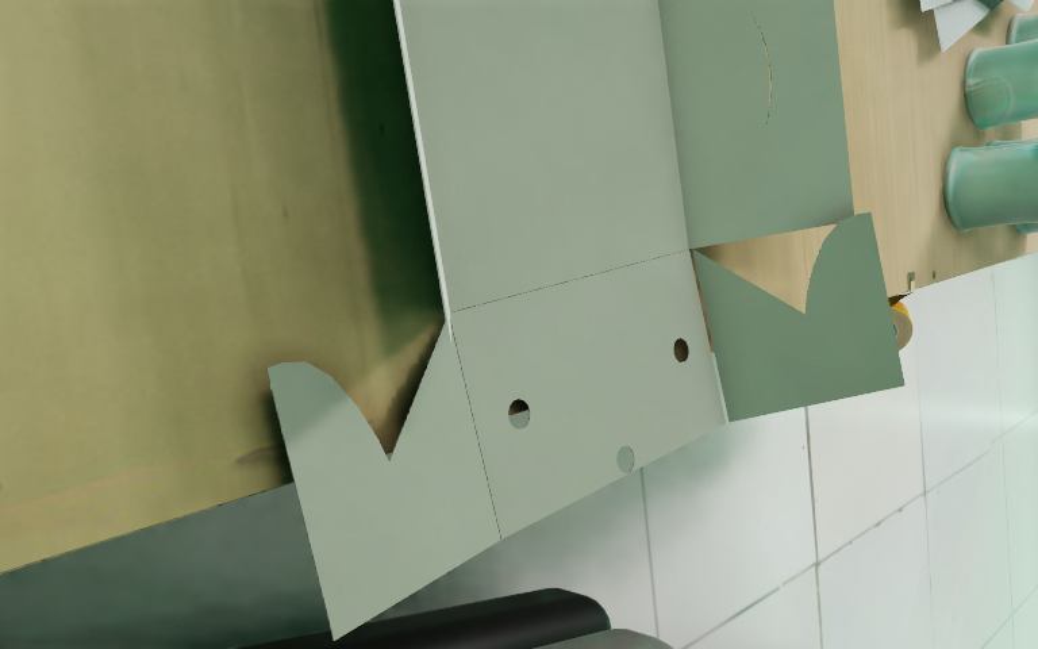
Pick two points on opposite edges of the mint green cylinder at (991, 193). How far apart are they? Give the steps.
True span: about 4.5 cm
Edges: (988, 146), (994, 225)
Span in the image = sqrt((994 - 988)^2 + (225 - 146)^2) = 79 px
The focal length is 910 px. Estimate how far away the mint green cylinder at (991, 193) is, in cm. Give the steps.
Depth = focal length * true span / span in the image = 910 * 4.5 / 79 = 51.8 cm
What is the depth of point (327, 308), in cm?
24.0
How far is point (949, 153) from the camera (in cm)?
53.7
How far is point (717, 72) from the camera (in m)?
0.34
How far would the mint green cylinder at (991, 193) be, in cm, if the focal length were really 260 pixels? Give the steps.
Depth = focal length * true span / span in the image = 260 * 4.5 / 79 = 14.8 cm
